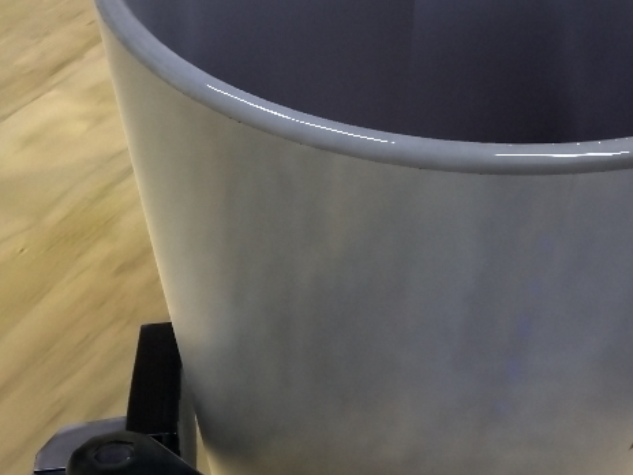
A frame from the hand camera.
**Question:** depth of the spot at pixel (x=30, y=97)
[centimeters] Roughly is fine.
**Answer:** 33 cm

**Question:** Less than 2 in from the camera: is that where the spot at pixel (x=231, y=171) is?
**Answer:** no

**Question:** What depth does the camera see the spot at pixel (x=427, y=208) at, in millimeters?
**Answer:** 82 mm

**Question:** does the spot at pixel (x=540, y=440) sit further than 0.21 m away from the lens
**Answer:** no

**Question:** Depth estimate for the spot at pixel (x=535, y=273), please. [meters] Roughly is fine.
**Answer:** 0.09 m

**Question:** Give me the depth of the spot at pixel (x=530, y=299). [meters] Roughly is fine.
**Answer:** 0.09 m

